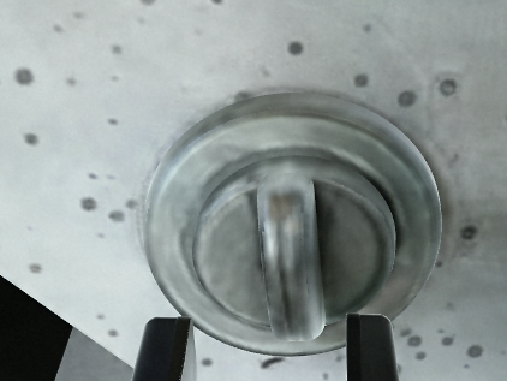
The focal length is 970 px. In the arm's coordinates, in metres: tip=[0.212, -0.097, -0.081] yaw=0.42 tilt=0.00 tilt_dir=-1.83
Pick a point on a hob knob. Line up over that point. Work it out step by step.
Hob knob: pixel (296, 260)
Spot straight below the gripper: (271, 308)
Error right in the picture ≈ 0.004 m
Error up in the picture ≈ 0.010 m
Picture right, in the arm's axes = (cos(yaw), sin(yaw)) = (cos(0.42), sin(0.42)) = (0.913, 0.408)
Picture up, in the arm's axes = (-sin(yaw), cos(yaw)) = (-0.408, 0.913)
Move = error right * picture right + error up * picture up = 0.004 * (0.913, 0.408) + 0.010 * (-0.408, 0.913) = (0.000, 0.011) m
Target = tip + move = (0.212, -0.097) + (0.000, 0.011) = (0.212, -0.086) m
Length of the move = sqrt(0.000^2 + 0.011^2) = 0.011 m
Lined up already (within 0.02 m)? 0.011 < 0.02, so yes
